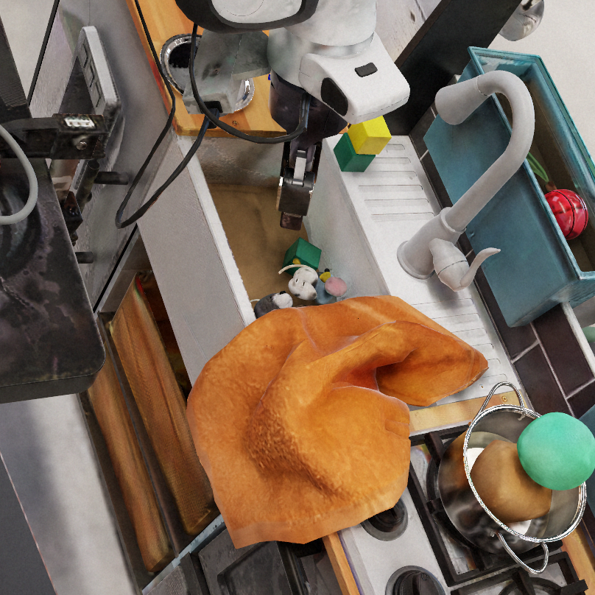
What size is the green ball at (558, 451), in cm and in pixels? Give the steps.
Physical size ~ 6.5 cm
Endpoints: (530, 423), (586, 480)
Size in the image = sqrt((586 - 530)**2 + (480 - 423)**2) = 80 px
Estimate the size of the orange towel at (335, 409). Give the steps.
Physical size ~ 29.7 cm
Endpoints: (199, 461), (482, 354)
Size in the image = sqrt((482 - 199)**2 + (461 - 354)**2) = 303 px
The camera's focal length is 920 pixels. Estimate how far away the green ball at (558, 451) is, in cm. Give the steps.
Depth = focal length * physical size / size in the image = 920 * 6.5 / 80 = 74.8 cm
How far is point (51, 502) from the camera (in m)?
1.25
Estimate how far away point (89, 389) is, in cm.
127.0
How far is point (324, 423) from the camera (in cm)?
77.8
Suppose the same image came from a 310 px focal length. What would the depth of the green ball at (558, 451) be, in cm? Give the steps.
Depth = focal length * physical size / size in the image = 310 * 6.5 / 80 = 25.2 cm
